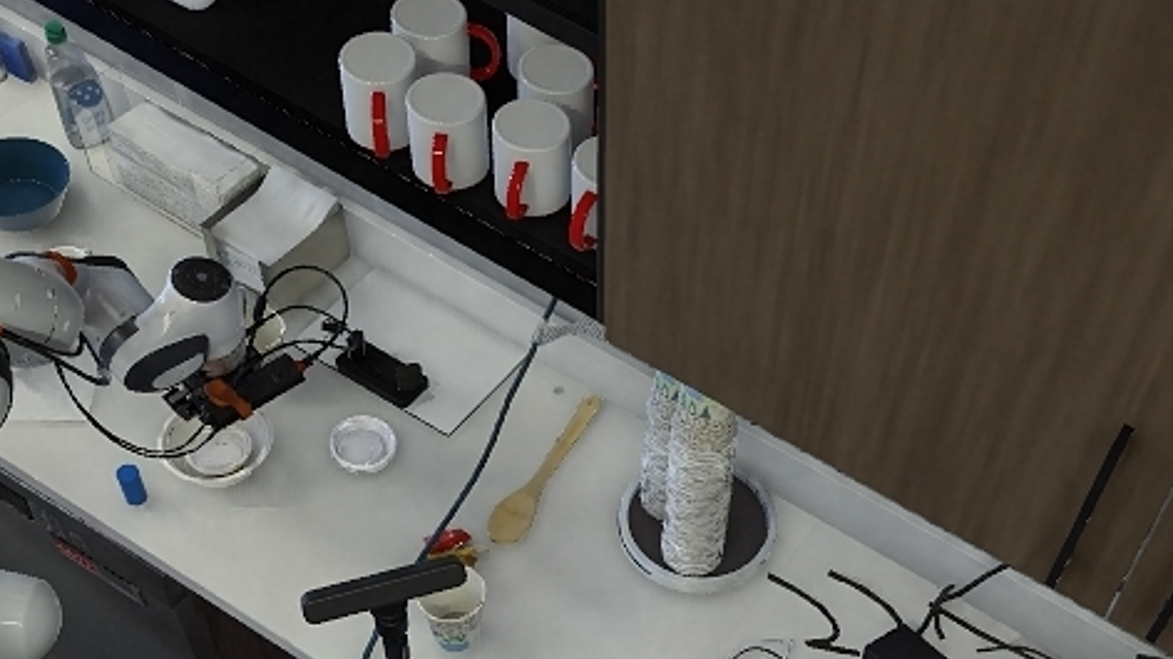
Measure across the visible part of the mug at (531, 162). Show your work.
Physical span ~ 12.1 cm
Edge pixels: (531, 100), (531, 215)
Span in the image = 215 - 100 = 115 px
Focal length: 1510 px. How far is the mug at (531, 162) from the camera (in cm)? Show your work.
Distance from the camera = focal length * physical span / span in the image = 1510 * 12.1 / 115 = 158.9 cm
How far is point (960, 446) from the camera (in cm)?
142.1
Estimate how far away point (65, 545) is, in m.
2.23
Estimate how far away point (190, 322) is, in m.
1.81
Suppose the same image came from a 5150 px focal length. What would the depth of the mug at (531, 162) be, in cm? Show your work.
Distance from the camera = focal length * physical span / span in the image = 5150 * 12.1 / 115 = 541.9 cm
